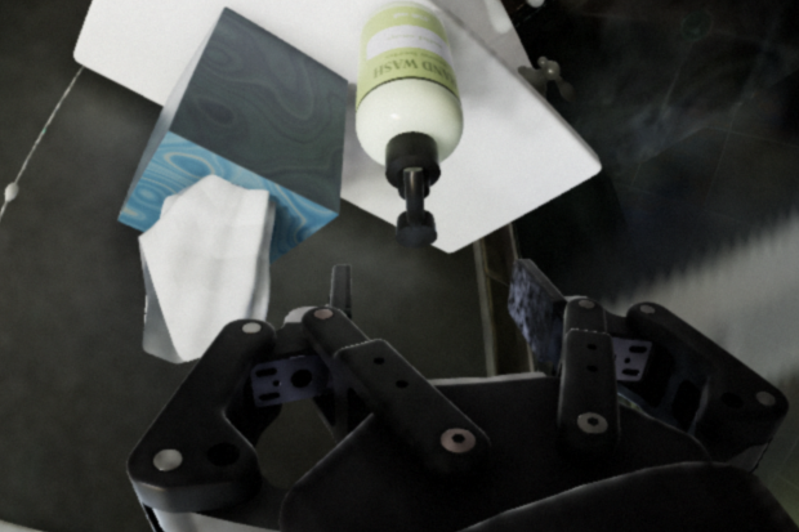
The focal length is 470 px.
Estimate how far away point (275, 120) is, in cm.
28.0
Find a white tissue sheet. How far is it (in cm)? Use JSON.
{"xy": [221, 256], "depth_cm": 24.8}
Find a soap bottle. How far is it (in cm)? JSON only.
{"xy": [413, 134], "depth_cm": 23.8}
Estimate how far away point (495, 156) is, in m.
0.418
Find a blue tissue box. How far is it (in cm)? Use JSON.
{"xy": [226, 112], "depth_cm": 25.6}
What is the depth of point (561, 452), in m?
0.069
